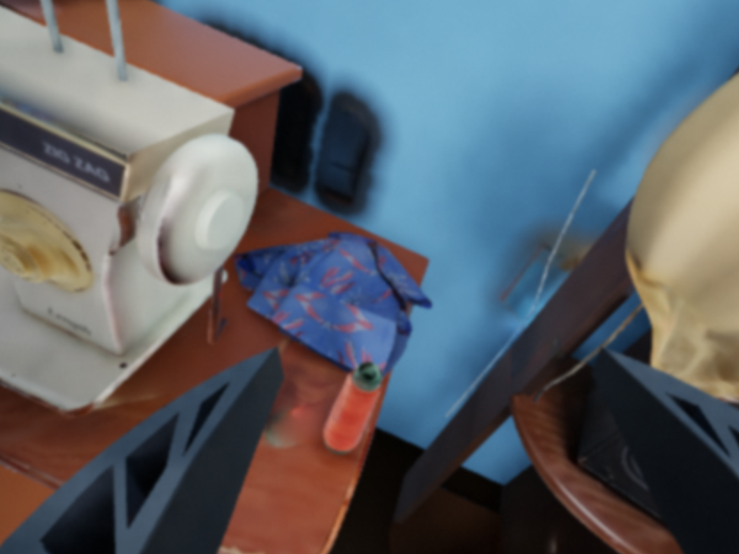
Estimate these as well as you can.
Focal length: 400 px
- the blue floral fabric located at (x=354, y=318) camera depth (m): 0.49
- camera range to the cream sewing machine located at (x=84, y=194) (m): 0.23
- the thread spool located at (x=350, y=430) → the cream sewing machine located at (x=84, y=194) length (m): 0.26
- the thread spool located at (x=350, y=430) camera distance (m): 0.35
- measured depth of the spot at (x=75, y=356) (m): 0.33
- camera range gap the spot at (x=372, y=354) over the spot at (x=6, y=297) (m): 0.11
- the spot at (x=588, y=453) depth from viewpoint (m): 0.50
